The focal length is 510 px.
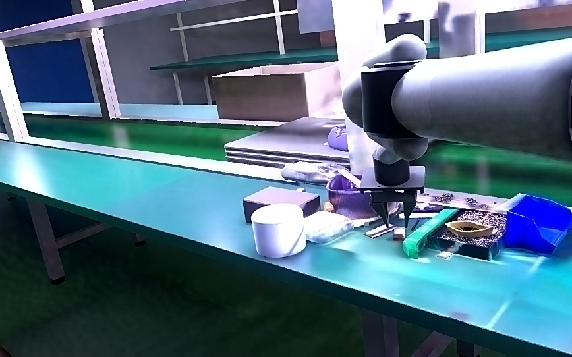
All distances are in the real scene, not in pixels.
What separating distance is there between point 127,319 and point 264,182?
4.215ft

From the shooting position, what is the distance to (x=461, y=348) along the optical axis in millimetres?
1698

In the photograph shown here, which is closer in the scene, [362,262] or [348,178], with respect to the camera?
[362,262]

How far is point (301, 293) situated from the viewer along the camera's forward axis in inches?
89.35

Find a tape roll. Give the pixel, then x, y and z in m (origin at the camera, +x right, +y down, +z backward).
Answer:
(489, 231), at (0.321, 0.084, -0.811)

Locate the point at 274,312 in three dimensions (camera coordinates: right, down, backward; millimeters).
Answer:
(-49, 564, -2148)

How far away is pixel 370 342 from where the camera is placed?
1246 mm

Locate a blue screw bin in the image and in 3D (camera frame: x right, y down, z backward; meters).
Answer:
(536,233), at (0.378, 0.083, -0.775)

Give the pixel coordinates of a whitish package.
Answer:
(315, 226)

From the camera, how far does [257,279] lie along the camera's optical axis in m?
2.443

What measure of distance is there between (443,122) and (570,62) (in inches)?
4.19

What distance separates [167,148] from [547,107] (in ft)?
5.758

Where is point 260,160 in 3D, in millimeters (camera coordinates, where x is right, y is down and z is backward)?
(-73, -52, -1467)

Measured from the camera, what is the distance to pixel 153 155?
68.79 inches

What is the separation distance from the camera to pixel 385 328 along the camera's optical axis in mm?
1211

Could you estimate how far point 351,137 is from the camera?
110.5cm

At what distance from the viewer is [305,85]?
191.7 centimetres

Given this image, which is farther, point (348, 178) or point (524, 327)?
point (348, 178)

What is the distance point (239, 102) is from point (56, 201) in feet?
3.165

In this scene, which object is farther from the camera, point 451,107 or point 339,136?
point 339,136
